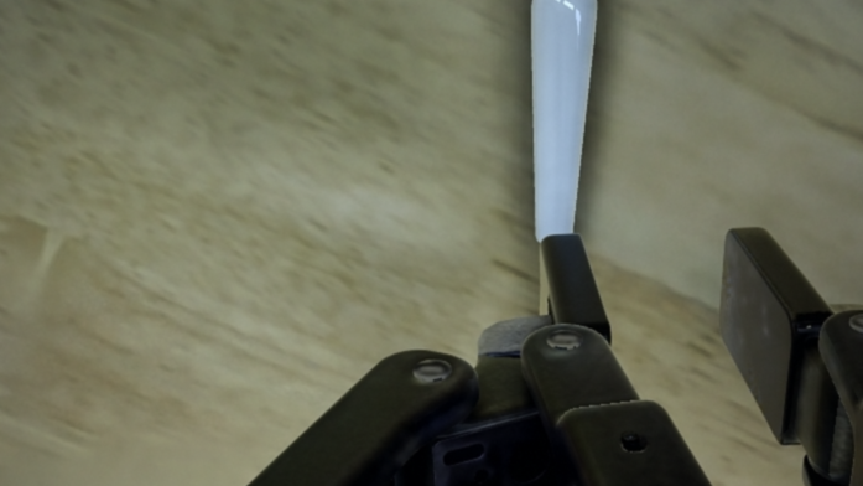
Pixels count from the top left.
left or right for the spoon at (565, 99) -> left
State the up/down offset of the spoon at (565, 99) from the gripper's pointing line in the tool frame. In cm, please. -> up by 2.2 cm
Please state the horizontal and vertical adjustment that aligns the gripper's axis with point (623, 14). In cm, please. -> right by 0.1 cm; up by 3.7 cm
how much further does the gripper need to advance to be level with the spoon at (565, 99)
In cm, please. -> approximately 4.2 cm
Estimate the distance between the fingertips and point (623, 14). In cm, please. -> approximately 6.6 cm
